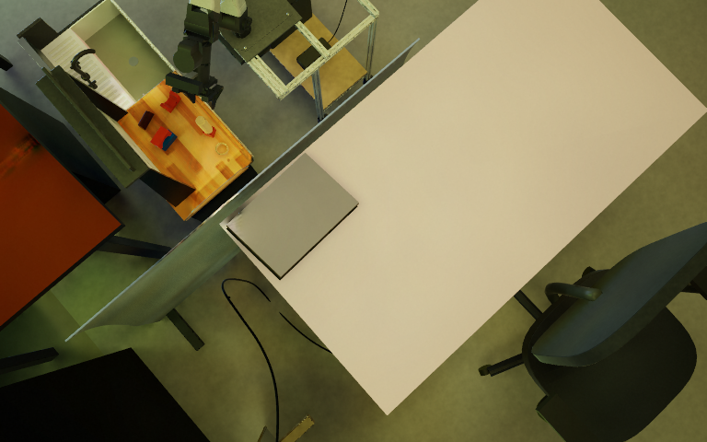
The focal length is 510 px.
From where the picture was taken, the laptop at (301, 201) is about 1.42 m away.
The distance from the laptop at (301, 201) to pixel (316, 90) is 0.55 m.
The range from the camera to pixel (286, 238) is 1.41 m.
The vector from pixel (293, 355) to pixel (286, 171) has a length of 0.94 m.
